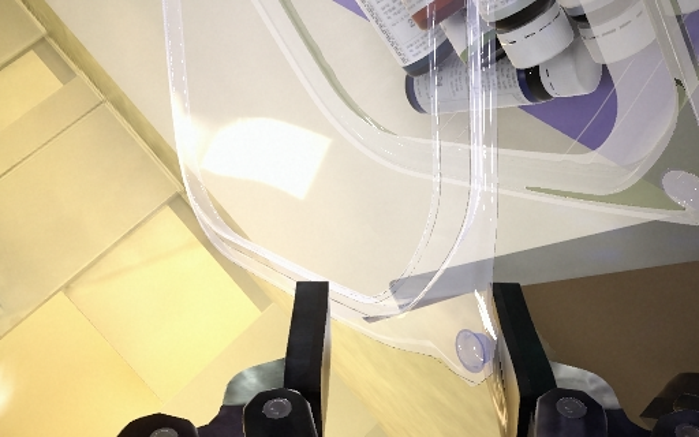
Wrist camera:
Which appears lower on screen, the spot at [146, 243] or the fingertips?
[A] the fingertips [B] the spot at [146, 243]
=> [A]
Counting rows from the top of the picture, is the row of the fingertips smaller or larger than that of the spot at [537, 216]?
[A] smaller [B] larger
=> [B]
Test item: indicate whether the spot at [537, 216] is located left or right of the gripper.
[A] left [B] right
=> [B]
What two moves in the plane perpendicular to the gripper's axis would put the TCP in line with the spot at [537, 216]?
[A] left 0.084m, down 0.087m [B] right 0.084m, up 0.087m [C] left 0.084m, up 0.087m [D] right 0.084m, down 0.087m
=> [D]
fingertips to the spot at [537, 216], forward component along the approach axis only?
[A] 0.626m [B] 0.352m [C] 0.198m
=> [C]
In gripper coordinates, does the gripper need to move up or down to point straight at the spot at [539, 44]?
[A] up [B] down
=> [A]
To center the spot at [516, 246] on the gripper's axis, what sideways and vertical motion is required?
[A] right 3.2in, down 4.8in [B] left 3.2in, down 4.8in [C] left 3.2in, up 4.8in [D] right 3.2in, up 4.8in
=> [A]
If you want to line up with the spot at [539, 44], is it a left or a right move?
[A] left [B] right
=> [B]
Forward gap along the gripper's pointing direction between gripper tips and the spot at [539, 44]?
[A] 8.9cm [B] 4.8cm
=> [A]
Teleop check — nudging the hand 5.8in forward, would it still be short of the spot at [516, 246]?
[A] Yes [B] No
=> [A]
